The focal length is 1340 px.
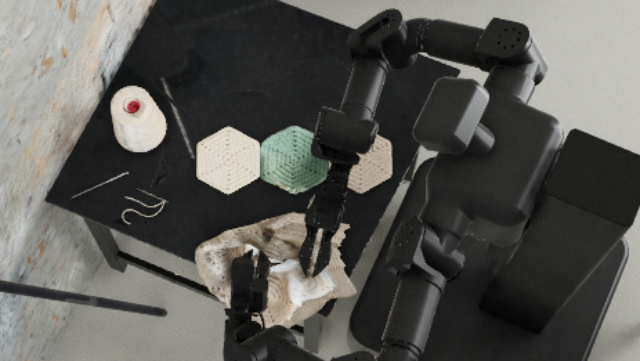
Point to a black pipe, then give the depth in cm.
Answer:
(87,300), 323.5 cm

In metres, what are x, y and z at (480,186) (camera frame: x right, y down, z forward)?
(0.320, 0.011, 2.680)

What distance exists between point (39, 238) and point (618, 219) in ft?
4.779

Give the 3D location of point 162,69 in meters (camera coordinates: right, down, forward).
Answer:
(-0.389, -0.273, 3.298)

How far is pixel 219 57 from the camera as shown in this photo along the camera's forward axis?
10.858 ft

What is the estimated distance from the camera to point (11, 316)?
10.912 feet

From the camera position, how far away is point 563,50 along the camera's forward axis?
413.2 cm

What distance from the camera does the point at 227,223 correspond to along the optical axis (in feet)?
10.420

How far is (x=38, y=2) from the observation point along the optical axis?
2694 mm

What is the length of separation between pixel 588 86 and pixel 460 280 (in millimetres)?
871

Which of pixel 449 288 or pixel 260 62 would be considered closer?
pixel 260 62

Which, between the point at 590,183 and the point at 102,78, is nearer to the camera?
the point at 590,183

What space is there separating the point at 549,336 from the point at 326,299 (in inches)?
29.33

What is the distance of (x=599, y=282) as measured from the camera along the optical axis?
358.6 cm

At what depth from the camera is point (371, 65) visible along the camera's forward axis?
2927 millimetres

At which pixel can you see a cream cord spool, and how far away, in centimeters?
[129,109], 308.0 centimeters

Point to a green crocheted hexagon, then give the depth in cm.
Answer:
(303, 172), 321.3 cm

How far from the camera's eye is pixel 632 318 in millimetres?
3872

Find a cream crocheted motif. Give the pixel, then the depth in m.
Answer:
[230,155], 3.224 m

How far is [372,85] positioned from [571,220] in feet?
1.755
